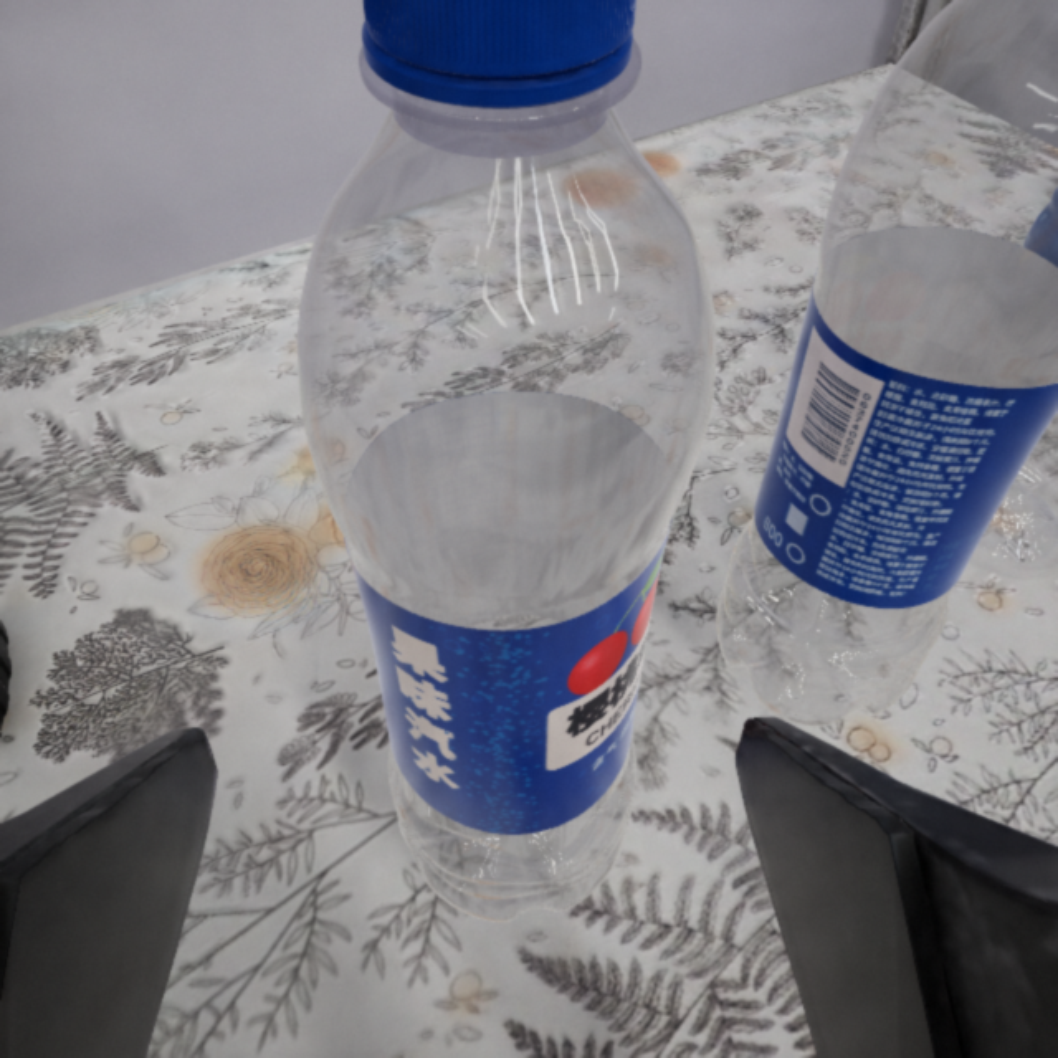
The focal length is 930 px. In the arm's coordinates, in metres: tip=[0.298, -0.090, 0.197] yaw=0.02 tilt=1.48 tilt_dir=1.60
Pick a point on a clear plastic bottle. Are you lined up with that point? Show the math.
Clear plastic bottle: pixel (462, 473)
Spot straight below the gripper: (491, 968)
Gap right in the image ≈ 0.001 m
Gap up in the image ≈ 0.009 m
Image right, in the arm's axes = (cos(yaw), sin(yaw)) = (cos(0.02), sin(0.02)) = (1.000, 0.020)
Image up, in the arm's axes = (-sin(yaw), cos(yaw)) = (-0.020, 1.000)
Move = gap right · image right + gap up · image up = 0.001 · (1.000, 0.020) + 0.009 · (-0.020, 1.000) = (0.001, 0.009) m
Goal = tip + move = (0.298, -0.090) + (0.001, 0.009) = (0.299, -0.081) m
Length of the move = √(0.001² + 0.009²) = 0.009 m
Lined up (within 0.02 m)? 0.009 < 0.02, so yes
